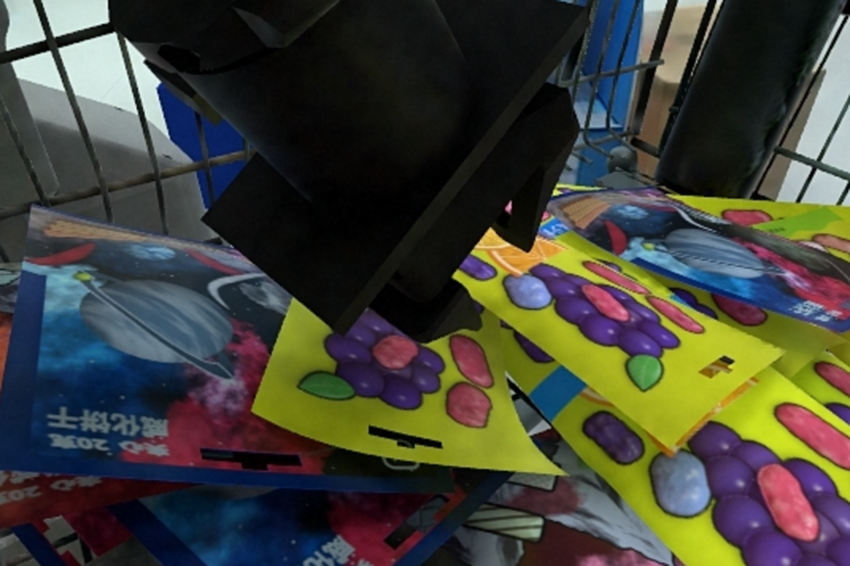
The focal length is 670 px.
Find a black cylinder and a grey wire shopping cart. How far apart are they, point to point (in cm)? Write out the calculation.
Black cylinder: pixel (715, 142), depth: about 45.1 cm
Grey wire shopping cart: pixel (626, 161), depth: about 58.7 cm
Difference across the image: about 1.3 cm
Depth difference = 58.7 - 45.1 = 13.6 cm
Distance = sqrt(difference across the image^2 + depth difference^2) = sqrt(1.3^2 + 13.6^2) = 13.7 cm
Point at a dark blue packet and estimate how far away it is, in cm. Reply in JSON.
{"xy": [771, 282], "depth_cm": 32.1}
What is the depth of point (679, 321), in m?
0.288
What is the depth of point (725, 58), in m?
0.437
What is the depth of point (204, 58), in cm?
12.4
